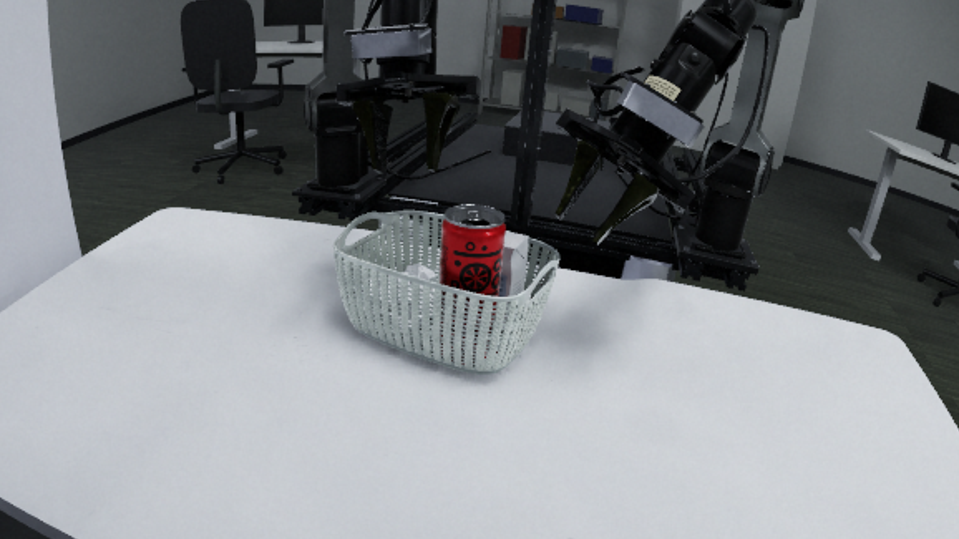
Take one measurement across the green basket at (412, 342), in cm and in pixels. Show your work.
True size ≈ 20.7 cm
Edge pixels: (335, 262), (540, 316)
Size in pixels = √((540 - 335)² + (316 - 262)²) = 212 px
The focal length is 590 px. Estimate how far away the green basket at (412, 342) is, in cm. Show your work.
Distance from the camera = focal length × true size / size in pixels = 590 × 20.7 / 212 = 57.6 cm
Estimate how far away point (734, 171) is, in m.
0.747
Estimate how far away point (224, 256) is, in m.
0.744
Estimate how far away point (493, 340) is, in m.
0.529
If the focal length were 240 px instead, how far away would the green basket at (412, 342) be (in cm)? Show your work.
Distance from the camera = focal length × true size / size in pixels = 240 × 20.7 / 212 = 23.4 cm
